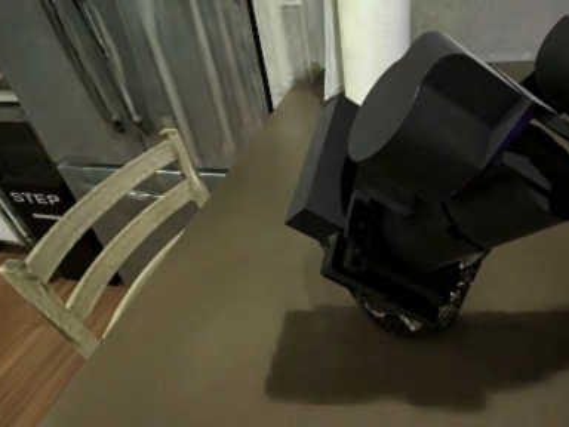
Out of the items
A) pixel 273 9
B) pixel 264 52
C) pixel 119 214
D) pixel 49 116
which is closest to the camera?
pixel 273 9

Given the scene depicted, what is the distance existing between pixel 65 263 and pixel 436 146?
6.854 ft

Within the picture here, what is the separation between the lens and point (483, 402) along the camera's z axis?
375 millimetres

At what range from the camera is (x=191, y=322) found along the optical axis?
519mm

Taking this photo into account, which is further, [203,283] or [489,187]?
[203,283]

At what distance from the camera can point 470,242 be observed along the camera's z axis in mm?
236

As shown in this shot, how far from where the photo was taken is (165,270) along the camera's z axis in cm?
60.3

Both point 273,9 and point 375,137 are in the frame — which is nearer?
point 375,137

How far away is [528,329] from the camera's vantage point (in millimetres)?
423

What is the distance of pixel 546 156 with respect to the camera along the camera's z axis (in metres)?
0.20

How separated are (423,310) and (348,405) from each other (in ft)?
0.50

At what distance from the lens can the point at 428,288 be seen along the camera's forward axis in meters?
0.28

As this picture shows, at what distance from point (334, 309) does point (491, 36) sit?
55.86 inches

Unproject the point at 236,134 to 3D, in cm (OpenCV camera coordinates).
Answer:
(-13.3, -22.2, 119.3)

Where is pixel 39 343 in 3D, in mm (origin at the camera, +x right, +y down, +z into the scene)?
(-984, 523, 1787)

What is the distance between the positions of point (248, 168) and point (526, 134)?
62.8 centimetres

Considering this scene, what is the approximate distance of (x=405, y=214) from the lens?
261 millimetres

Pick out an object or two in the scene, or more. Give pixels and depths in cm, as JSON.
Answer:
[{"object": "wooden chair", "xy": [79, 303], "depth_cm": 70.8}]
